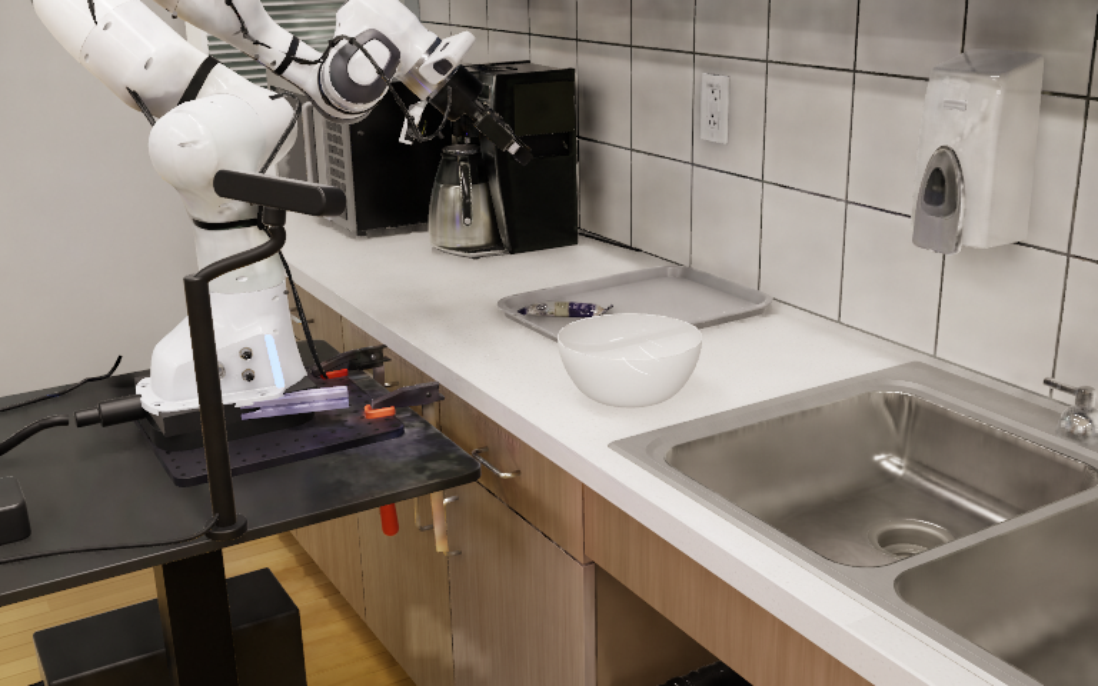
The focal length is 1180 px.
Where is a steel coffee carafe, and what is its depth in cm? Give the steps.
Position in the image: (465, 207)
Edges: (465, 154), (465, 251)
Apparent size = 251 − 154 = 97 px
True size ≈ 19.4 cm
Distance from the camera = focal length × true size ÷ apparent size = 1180 × 19.4 ÷ 97 = 236.0 cm
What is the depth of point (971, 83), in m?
1.515
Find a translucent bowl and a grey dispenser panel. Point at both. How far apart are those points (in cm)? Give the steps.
Translucent bowl: at (612, 370), depth ≈ 153.7 cm
Grey dispenser panel: at (931, 225), depth ≈ 158.3 cm
Gap across the image ≈ 47.2 cm
Depth gap = 158.3 − 153.7 = 4.6 cm
Total distance = √(gap across the image² + depth gap²) = √(47.2² + 4.6²) = 47.4 cm
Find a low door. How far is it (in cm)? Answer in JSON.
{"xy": [336, 542], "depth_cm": 255.1}
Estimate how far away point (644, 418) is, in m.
1.575
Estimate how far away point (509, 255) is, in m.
2.398
